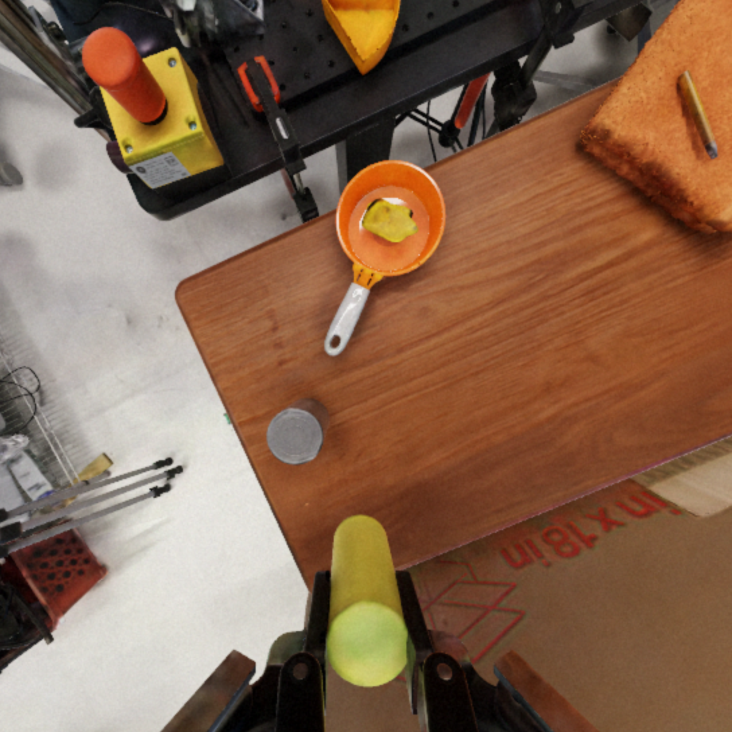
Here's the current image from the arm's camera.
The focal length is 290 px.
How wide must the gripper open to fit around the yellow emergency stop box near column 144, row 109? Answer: 8.0 centimeters or so.
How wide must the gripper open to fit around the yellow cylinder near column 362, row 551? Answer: 2.7 centimeters or so.
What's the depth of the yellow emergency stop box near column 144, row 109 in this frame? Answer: I'd estimate 21.9 centimeters.
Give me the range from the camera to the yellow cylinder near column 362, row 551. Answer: Its depth is about 12.8 centimeters.
